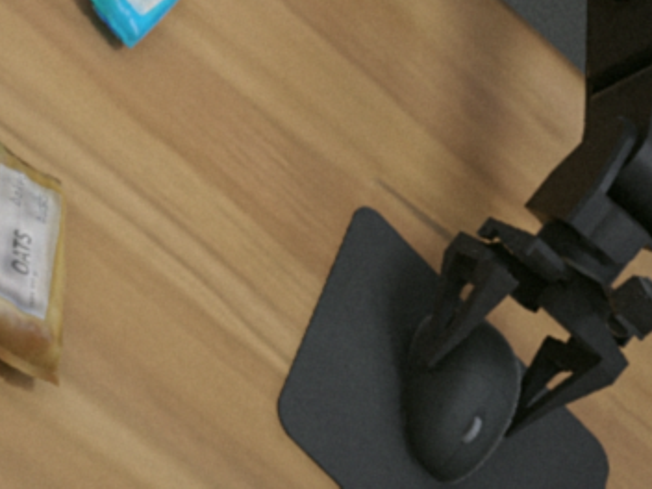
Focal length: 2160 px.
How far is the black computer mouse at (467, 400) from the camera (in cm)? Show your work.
Physical size ≈ 7.2 cm
Edges: (404, 396), (516, 404)
Size in the image = √((516 - 404)² + (404 - 396)²) = 112 px
Distance = focal length × physical size / size in the image = 2160 × 7.2 / 112 = 138.9 cm
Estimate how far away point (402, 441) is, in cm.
132.4
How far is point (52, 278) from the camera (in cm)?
113.8
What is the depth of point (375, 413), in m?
1.32
